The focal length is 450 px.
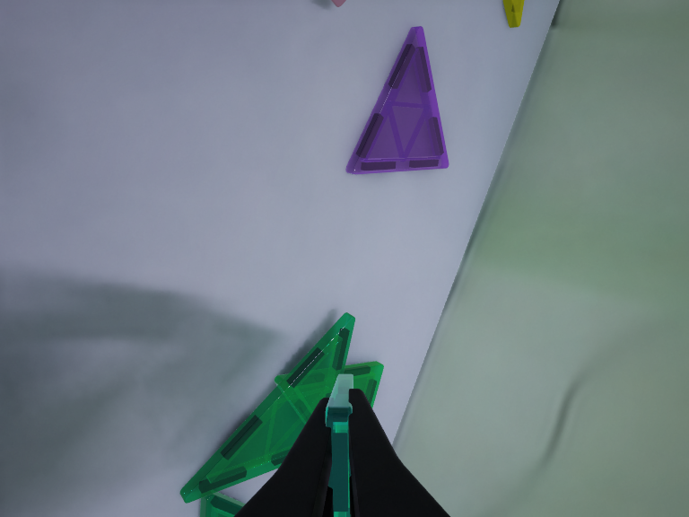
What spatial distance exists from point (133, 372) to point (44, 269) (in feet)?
0.15

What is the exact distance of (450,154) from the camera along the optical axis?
0.808 feet

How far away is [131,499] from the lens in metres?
0.17

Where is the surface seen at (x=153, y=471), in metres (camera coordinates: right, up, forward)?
(-0.071, -0.079, 0.168)

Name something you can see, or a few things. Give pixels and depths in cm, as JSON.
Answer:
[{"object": "purple triangle tile", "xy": [398, 124], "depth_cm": 20.3}, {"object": "green triangle tile", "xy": [253, 441], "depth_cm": 18.8}, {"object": "yellow triangle tile", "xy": [513, 20], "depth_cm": 24.5}]

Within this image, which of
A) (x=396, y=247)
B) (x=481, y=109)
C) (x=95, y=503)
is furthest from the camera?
(x=481, y=109)

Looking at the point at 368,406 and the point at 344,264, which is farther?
the point at 344,264

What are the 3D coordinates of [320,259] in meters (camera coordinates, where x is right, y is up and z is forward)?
(-0.010, -0.001, 0.199)

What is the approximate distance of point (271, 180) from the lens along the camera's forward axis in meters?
0.17

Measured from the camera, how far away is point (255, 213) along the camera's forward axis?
169 millimetres

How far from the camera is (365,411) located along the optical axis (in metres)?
0.09

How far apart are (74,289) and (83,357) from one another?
0.02m

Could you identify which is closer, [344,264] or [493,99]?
[344,264]

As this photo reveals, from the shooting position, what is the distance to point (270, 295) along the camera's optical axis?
184mm

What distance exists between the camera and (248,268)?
0.17 m

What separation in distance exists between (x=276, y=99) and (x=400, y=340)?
155 millimetres

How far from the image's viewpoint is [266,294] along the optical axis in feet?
0.60

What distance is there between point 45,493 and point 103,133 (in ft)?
0.37
